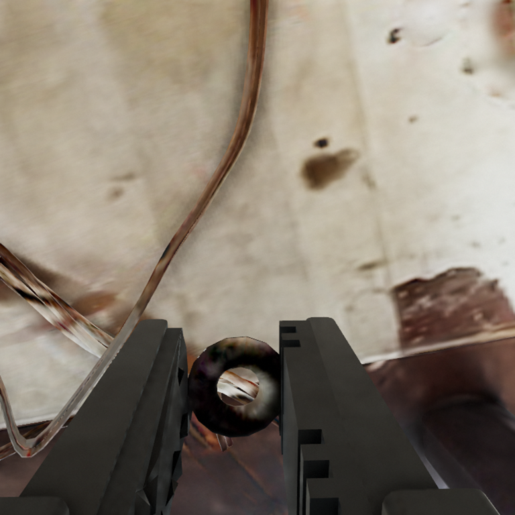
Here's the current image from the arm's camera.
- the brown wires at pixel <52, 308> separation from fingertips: 10.2 cm
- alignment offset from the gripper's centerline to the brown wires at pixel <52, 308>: left: 5.7 cm; down: 2.1 cm
